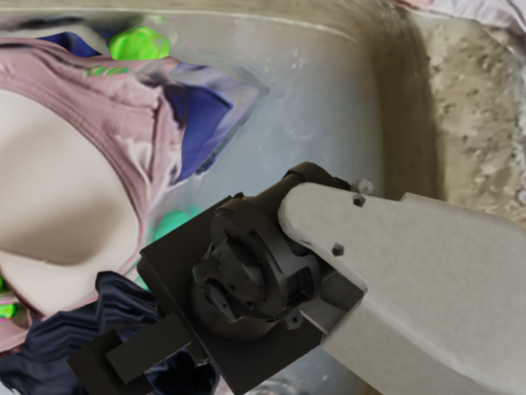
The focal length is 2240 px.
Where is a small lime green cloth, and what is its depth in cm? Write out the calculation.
Pixel: (137, 37)
Edge pixels: (106, 42), (169, 42)
Size in pixels = 169 - 106 = 63 px
Real size: about 4.7 cm
Distance from the camera = focal length * real size / size in pixels = 2240 * 4.7 / 63 = 167.1 cm
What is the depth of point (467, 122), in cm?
158.0
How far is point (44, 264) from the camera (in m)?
1.562
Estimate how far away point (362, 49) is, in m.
1.648
